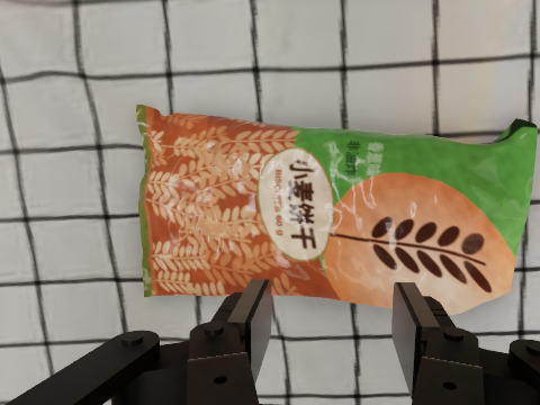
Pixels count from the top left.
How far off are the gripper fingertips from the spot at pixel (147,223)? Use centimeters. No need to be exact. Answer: approximately 13 cm
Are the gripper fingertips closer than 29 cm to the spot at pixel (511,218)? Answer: yep
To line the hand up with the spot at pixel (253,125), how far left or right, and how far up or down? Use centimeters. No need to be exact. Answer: 4 cm to the left, 6 cm up
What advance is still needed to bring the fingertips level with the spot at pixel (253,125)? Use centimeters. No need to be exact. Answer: approximately 8 cm
